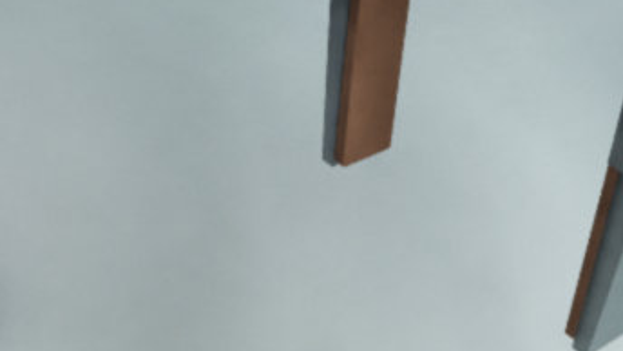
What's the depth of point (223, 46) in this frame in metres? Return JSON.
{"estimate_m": 0.404}
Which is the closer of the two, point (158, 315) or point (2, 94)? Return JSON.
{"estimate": "point (158, 315)"}
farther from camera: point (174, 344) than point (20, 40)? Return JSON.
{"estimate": false}
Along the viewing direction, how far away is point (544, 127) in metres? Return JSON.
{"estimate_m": 0.368}
